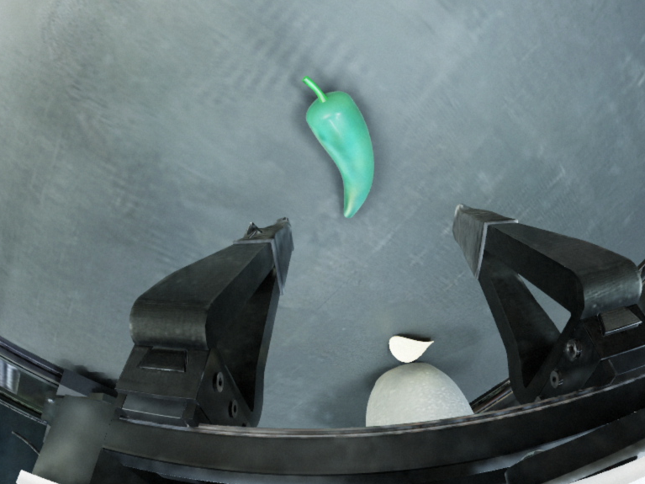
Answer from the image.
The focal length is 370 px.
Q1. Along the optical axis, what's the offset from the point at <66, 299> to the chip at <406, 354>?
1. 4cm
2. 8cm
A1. 2. 8cm

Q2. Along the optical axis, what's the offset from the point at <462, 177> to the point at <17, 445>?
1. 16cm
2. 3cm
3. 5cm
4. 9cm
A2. 1. 16cm

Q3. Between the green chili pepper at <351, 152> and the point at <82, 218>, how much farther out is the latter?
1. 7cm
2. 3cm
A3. 2. 3cm

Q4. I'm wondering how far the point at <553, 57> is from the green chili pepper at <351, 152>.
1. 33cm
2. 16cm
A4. 2. 16cm

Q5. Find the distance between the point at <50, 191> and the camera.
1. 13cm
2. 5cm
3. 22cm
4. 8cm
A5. 3. 22cm

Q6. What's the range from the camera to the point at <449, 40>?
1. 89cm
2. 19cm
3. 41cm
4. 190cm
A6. 2. 19cm

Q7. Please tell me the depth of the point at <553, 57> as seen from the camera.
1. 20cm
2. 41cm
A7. 1. 20cm

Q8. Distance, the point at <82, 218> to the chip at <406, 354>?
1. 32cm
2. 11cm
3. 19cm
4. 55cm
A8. 1. 32cm

